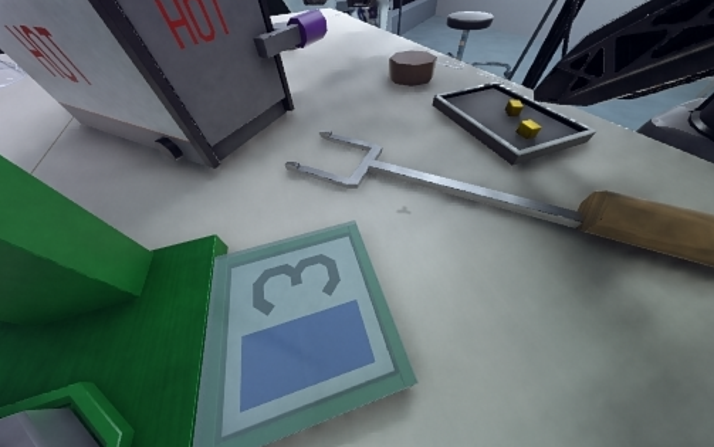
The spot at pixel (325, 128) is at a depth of 17.4 centimeters.
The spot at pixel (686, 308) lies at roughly 8.2 centimeters from the camera.
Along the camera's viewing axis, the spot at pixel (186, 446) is 5.6 centimeters out.
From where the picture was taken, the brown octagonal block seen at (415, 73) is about 20.6 centimeters away.
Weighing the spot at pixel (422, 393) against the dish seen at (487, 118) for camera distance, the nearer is the spot at pixel (422, 393).
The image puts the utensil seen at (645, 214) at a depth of 8.7 centimeters.
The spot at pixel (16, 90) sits 25.8 centimeters from the camera.
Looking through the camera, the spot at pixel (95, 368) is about 6.8 centimeters away.
